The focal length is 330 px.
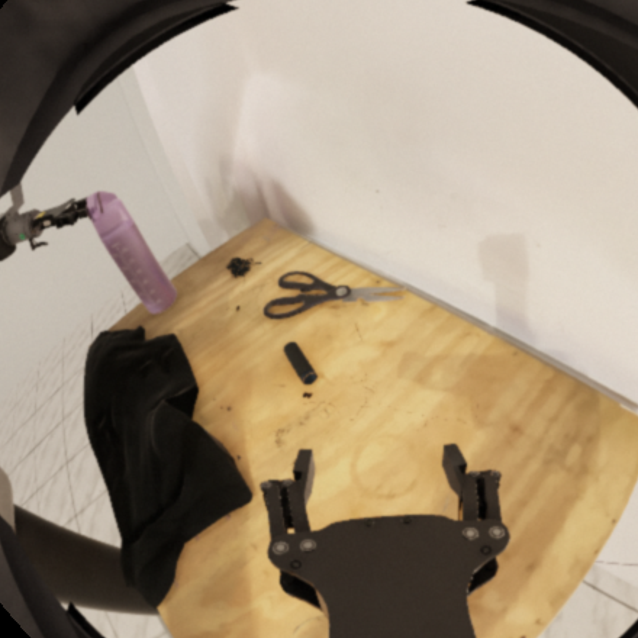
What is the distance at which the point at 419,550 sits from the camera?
93 mm

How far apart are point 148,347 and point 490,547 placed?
1.807 feet

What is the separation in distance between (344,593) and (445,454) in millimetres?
99

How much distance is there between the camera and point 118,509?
0.315 m

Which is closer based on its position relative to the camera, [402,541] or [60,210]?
[402,541]

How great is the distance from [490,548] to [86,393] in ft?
2.033

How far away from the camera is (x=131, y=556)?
0.878 ft

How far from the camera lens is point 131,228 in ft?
1.605

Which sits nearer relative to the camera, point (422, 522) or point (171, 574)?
point (422, 522)

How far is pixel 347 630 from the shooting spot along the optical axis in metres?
0.066

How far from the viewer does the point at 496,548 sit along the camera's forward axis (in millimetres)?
84

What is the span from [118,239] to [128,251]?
28 millimetres

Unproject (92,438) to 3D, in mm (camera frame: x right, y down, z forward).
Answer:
(-360, 184, 408)

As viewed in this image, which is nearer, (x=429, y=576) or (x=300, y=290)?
(x=429, y=576)

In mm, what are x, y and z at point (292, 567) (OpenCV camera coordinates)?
(-13, 86, 92)

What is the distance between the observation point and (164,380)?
436 millimetres

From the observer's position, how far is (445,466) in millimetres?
155
